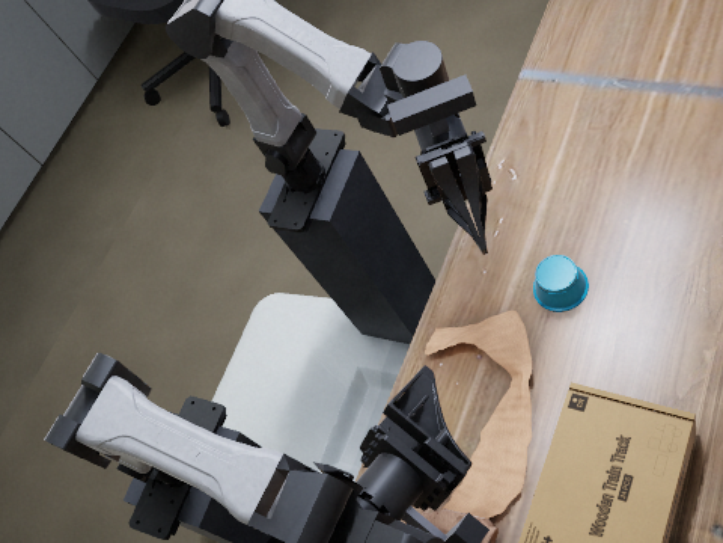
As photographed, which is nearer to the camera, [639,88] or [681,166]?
[681,166]

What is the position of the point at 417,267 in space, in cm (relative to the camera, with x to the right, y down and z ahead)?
(11.4, -0.8, 163.7)

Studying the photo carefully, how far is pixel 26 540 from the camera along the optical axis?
227.0cm

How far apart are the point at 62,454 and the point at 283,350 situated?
94.6 centimetres

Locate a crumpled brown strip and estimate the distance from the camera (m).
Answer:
[493, 450], 1.022 m

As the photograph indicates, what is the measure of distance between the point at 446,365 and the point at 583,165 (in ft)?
1.193

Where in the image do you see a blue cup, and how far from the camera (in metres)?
(558, 282), 1.061 metres

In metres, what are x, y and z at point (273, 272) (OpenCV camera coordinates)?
(-0.260, 0.002, 2.424)

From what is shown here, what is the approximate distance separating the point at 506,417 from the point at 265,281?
1.468 meters

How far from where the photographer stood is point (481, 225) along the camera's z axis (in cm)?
91.4

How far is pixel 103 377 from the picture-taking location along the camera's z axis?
2.468ft

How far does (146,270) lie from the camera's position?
2.614 metres

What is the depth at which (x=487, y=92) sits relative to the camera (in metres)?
2.470

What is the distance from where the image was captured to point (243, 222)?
8.423ft

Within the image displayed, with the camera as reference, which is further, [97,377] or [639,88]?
[639,88]

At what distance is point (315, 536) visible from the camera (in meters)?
0.690

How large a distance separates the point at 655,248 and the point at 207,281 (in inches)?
65.53

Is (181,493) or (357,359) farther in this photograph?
(357,359)

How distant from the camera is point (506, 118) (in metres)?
1.282
